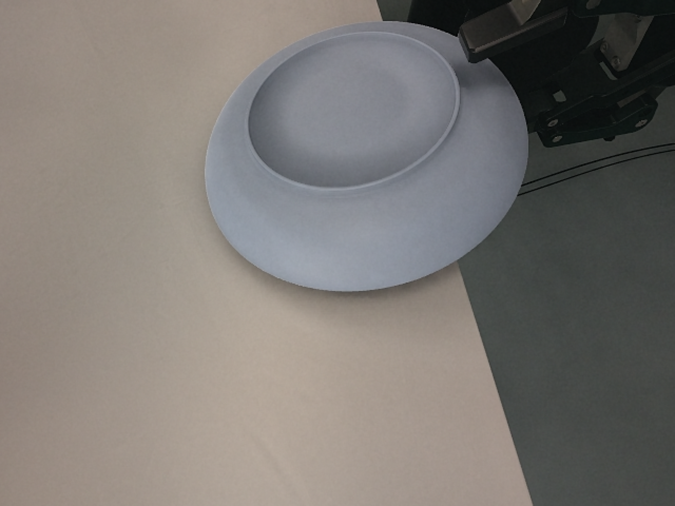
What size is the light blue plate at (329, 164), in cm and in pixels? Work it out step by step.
Physical size ≈ 17.3 cm
Edge pixels: (210, 208), (520, 104)
Size in the image = √((520 - 210)² + (208 - 104)²) = 327 px
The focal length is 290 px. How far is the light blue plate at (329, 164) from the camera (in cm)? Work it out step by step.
Distance from the camera = focal length × physical size / size in the image = 290 × 17.3 / 327 = 15.3 cm
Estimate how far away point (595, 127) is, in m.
0.177
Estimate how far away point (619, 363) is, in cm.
83.3
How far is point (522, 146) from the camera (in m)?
0.148
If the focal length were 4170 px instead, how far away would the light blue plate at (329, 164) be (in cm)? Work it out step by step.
Distance from the camera = focal length × physical size / size in the image = 4170 × 17.3 / 327 = 220.6 cm
